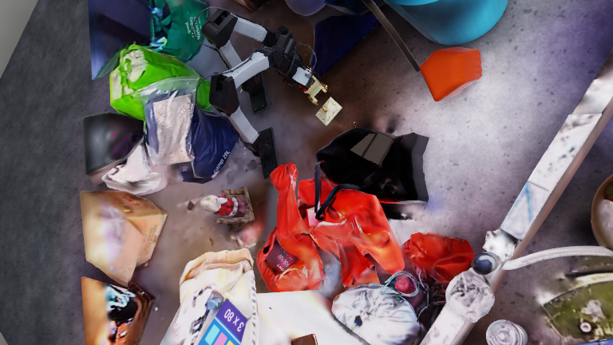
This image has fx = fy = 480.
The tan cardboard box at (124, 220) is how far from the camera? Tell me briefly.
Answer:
Close to 227 centimetres.
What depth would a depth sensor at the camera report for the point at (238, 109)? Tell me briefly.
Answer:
Roughly 173 centimetres.
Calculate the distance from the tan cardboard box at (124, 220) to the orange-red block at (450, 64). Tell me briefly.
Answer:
Close to 162 centimetres.
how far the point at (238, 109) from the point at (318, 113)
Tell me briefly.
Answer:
Roughly 39 centimetres.
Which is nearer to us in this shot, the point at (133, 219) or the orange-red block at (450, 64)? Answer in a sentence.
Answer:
It's the orange-red block at (450, 64).
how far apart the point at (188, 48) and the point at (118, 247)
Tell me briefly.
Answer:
Somewhere around 102 centimetres.
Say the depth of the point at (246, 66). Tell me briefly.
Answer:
Maybe 169 centimetres.
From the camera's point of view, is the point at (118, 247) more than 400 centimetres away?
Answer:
no
